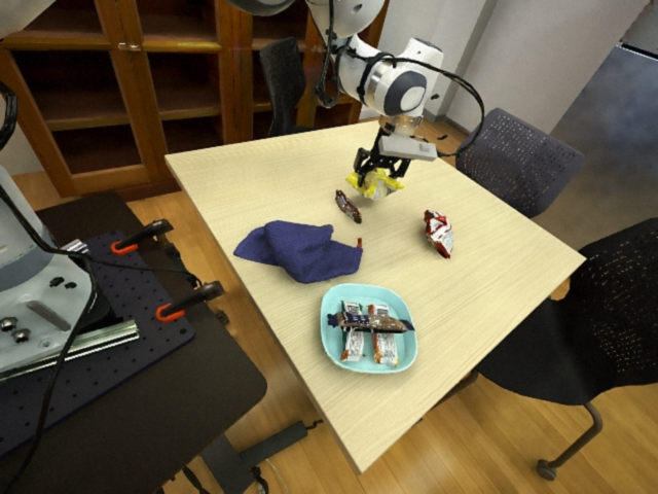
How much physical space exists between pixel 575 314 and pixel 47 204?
241.4cm

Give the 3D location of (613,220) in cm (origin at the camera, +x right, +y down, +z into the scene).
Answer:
(149.7, -13.8, 160.9)

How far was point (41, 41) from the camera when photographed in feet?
3.524

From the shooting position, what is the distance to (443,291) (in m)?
0.716

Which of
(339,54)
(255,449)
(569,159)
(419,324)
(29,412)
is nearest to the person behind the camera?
(29,412)

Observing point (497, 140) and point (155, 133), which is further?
point (155, 133)

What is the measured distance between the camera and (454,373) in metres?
0.580

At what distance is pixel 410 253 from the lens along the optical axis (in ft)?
2.576

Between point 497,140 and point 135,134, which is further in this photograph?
point 135,134

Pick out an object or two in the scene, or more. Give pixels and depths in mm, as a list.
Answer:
- yellow snack bag (376,190): 795 mm
- snack bar (370,323): 553 mm
- chair (280,125): 1540 mm
- purple-blue cloth (316,258): 622 mm

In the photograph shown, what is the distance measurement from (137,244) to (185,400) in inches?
13.46

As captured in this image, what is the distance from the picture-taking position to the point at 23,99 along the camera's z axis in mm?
1151

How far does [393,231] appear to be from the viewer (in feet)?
2.739

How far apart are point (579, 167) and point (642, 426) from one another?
3.850 ft

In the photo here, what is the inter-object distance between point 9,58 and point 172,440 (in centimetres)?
143.9

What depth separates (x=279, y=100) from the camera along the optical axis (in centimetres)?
147.0

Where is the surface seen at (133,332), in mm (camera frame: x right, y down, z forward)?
(-297, 130, 464)

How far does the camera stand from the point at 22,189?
1.621 meters
